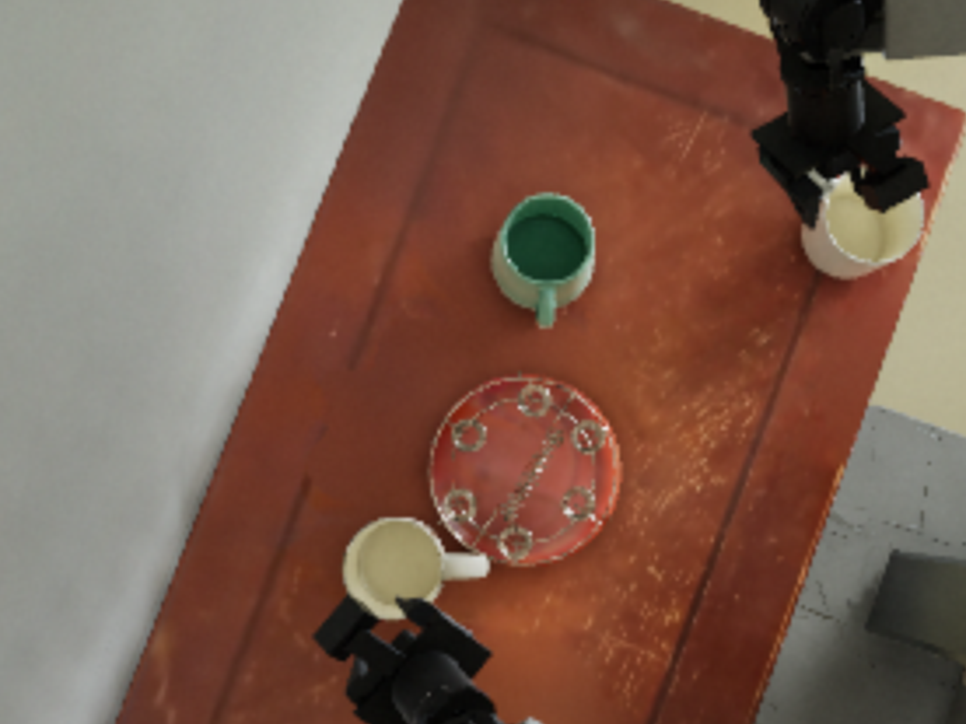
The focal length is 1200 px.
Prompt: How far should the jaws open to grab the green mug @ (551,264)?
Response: 4.2 inches.

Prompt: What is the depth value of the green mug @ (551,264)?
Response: 46.1 inches.

